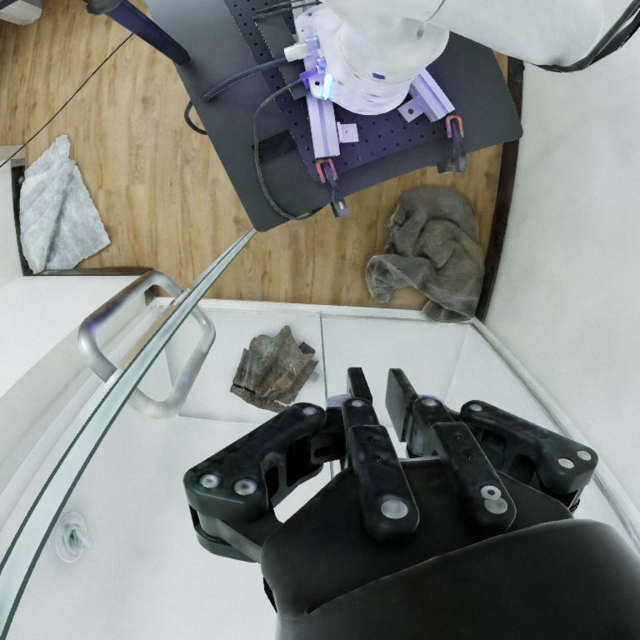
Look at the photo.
### Say the depth of the crumpled bath mat located at [434, 262].
1.334 meters

### Quick one: depth of the clamp located at [460, 163]?
0.504 meters

### Estimate the camera's range to the shower door located at [92, 420].
0.148 meters

### Determine whether the loose cord located at [250, 72] or the surface at [2, 364] is closer to the camera.
The loose cord located at [250, 72]

### Depth estimate for the surface at [449, 5], please.
0.124 meters

### How far from the camera would you say the surface at [234, 389] is?
1.579 meters

